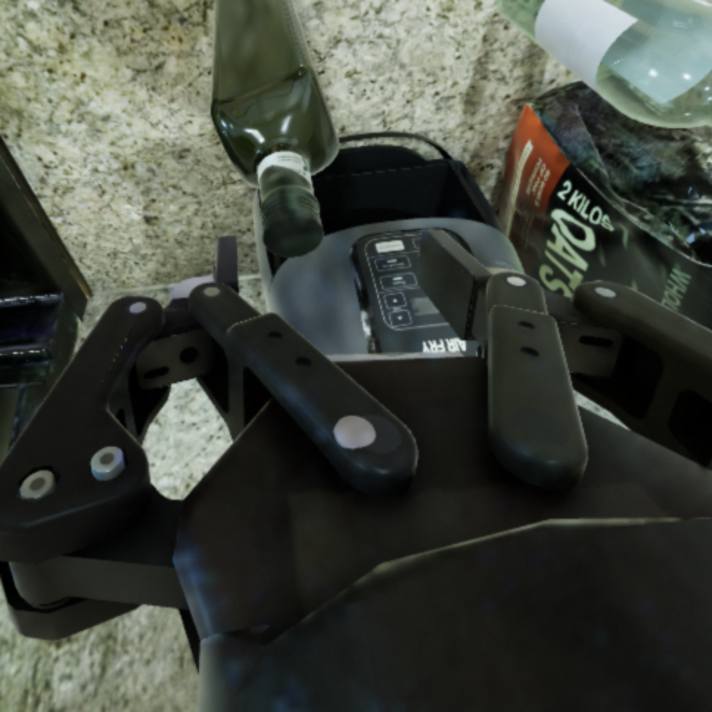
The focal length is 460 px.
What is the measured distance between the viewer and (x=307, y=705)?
4.5cm

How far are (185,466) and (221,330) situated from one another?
536mm

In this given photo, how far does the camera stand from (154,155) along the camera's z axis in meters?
0.47

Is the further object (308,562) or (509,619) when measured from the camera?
(308,562)

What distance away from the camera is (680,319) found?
12.3 cm

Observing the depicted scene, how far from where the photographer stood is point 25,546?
64 millimetres

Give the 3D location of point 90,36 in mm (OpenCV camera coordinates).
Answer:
(-262, -313, 325)

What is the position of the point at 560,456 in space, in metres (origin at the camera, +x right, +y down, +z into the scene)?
(0.024, 0.009, 0.080)

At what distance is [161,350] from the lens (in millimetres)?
107

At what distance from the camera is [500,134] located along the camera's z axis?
56.6cm

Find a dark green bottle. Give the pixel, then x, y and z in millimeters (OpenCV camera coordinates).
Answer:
(298, 140), at (-36, -129, 242)

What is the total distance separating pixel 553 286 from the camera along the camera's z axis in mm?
627

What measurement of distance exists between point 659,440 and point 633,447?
38 mm

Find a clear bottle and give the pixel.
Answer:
(613, 6)

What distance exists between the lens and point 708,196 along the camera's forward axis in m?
0.45

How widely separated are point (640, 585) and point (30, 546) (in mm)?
67
